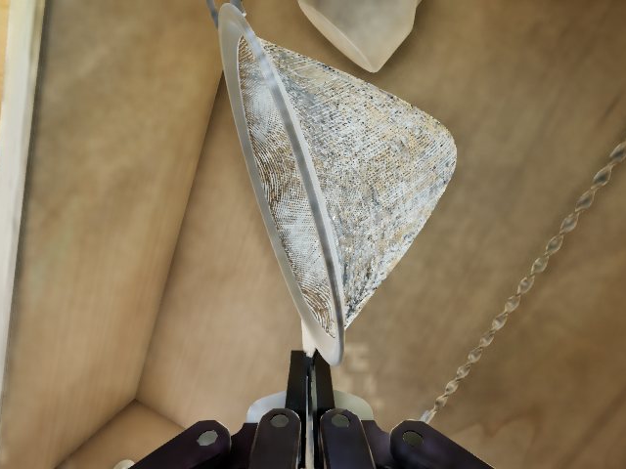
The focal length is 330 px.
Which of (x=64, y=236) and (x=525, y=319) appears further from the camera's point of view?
(x=525, y=319)

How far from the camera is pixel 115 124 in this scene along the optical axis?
0.116m

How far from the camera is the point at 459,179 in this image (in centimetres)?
14.4

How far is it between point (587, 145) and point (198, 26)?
0.161 m

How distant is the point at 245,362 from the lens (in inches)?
7.46

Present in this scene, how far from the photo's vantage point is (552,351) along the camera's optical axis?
147mm

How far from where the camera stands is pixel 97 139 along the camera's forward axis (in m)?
0.112

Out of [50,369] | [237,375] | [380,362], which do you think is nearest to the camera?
[50,369]

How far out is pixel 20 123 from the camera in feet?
0.304

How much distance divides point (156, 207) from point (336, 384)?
0.129 m

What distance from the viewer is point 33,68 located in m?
0.088

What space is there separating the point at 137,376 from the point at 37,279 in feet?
0.402

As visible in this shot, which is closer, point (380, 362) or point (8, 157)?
point (8, 157)

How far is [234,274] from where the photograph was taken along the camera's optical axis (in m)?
0.181

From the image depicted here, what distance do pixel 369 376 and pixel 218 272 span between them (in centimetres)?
9.7

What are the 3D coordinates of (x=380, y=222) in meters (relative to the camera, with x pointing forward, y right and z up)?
(0.072, 0.014, 0.003)

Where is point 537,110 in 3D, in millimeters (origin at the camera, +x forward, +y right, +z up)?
(132, 88, 49)
